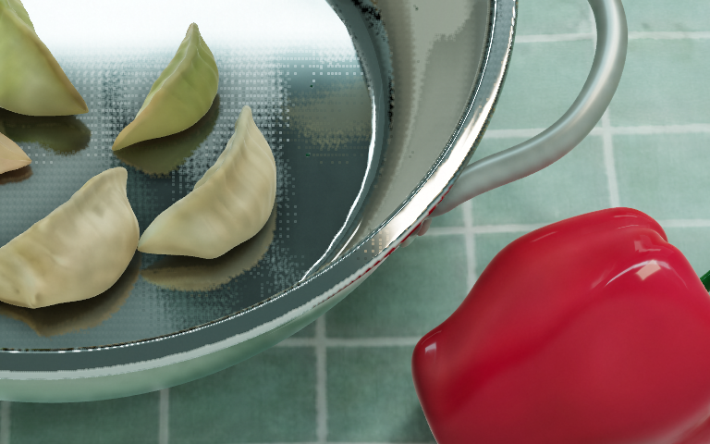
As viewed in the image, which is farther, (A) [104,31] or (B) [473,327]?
(A) [104,31]

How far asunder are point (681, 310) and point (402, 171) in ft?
0.430

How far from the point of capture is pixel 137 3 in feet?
2.761

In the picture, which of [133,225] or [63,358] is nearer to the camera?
[63,358]

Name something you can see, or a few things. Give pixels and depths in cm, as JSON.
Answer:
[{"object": "green dumpling", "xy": [197, 93], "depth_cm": 80.3}, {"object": "white dumpling", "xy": [238, 213], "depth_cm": 77.4}]

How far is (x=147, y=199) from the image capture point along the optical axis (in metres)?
0.797

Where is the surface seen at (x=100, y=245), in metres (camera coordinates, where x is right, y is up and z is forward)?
(-0.077, -0.007, 0.762)

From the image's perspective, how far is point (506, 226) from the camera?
792 millimetres

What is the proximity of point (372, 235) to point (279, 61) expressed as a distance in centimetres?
14.0

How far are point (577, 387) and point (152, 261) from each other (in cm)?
15.6

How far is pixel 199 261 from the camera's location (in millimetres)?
784

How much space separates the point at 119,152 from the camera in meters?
0.807

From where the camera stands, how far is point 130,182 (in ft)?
2.625

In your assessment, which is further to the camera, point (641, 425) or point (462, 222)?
point (462, 222)

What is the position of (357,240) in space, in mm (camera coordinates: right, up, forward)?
(1, -6, 785)

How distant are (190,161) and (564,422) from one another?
17.2 cm

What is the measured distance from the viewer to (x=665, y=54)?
2.737 feet

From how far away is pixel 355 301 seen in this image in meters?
0.778
